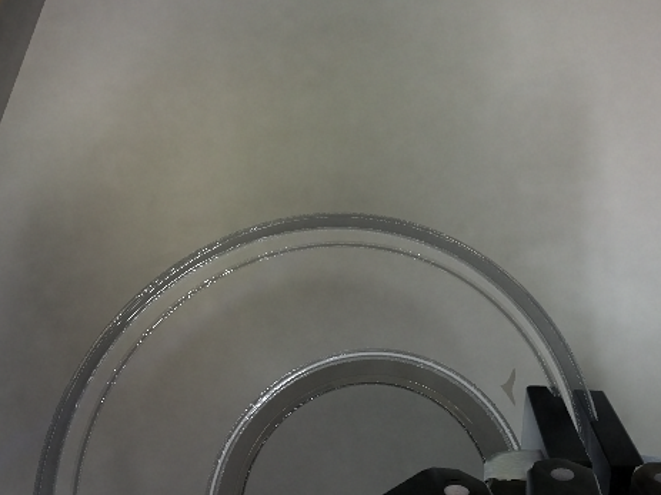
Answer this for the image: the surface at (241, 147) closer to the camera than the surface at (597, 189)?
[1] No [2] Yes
[1]
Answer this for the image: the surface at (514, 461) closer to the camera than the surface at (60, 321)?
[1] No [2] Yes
[2]
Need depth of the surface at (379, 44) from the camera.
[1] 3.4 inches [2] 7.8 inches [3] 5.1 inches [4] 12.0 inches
[4]
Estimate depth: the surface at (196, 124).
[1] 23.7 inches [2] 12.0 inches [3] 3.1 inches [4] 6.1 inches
[2]
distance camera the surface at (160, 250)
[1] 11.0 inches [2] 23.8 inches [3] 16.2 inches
[1]
